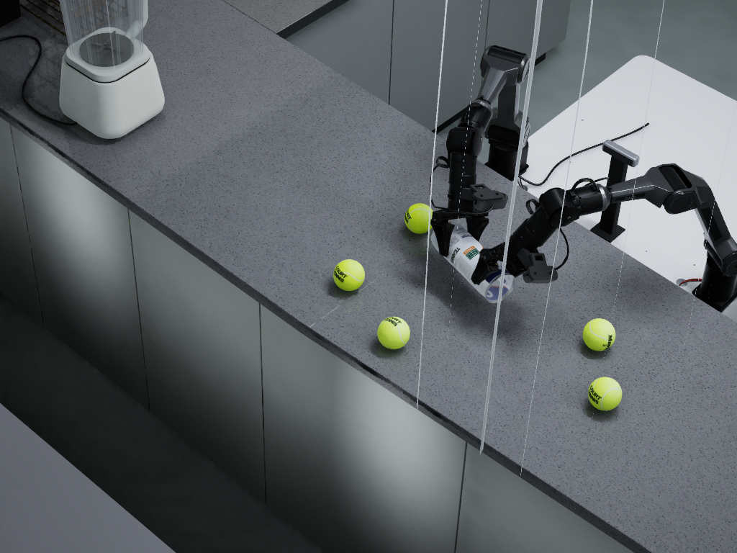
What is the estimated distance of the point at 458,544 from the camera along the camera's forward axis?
3523 mm

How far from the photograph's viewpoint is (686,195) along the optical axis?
3.28m

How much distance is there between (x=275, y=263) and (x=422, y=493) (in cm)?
59.3

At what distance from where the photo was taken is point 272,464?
12.983ft

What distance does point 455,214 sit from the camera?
339.6 centimetres

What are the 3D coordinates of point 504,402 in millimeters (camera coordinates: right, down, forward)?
(274, 252, 3264)

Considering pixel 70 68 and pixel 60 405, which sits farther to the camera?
pixel 60 405

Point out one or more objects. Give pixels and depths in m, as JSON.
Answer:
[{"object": "yellow tennis ball", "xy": [389, 329], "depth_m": 3.315}, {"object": "blender", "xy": [130, 109], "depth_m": 3.766}]

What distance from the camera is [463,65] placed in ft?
16.31

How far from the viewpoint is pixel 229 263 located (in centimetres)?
352.5

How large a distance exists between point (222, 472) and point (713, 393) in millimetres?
1431

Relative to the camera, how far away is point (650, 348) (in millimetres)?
3380

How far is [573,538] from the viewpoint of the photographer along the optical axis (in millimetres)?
3193

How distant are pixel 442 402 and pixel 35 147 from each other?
1326 mm

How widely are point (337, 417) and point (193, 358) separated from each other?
1.689ft

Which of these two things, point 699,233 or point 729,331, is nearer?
point 729,331

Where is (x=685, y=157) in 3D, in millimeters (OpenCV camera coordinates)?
(774, -291, 3966)
